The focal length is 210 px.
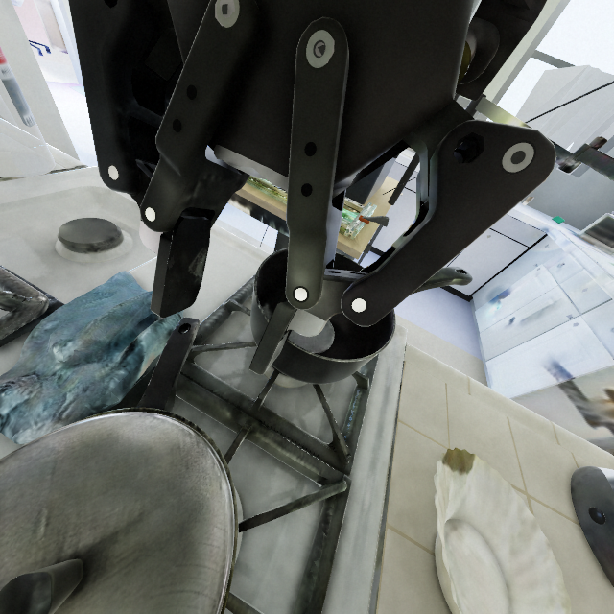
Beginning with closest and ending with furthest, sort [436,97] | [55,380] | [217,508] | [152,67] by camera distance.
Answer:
[436,97] < [152,67] < [217,508] < [55,380]

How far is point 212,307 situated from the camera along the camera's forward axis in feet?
1.099

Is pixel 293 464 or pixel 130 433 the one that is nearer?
pixel 130 433

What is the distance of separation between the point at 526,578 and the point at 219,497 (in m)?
0.315

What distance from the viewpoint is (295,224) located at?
0.198 feet

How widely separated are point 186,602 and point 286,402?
0.657 feet

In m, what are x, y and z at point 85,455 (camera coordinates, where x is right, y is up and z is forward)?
(-0.134, -0.090, 0.128)

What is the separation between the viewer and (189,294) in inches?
4.12

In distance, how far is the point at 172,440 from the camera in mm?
145

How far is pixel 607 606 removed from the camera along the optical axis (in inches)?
9.06

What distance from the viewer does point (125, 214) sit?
1.444ft

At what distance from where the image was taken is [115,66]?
66mm

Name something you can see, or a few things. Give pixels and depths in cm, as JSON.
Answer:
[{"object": "burner grate", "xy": [249, 406], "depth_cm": 25.4}, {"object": "white fluted container", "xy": [487, 517], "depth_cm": 23.5}]

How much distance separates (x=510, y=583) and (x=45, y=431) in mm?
453

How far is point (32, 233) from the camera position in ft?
1.183

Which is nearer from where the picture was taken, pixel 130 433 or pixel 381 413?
pixel 130 433

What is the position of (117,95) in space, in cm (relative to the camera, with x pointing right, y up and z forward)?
(-6.1, 6.8, 6.8)

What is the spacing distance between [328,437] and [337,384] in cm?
8.0
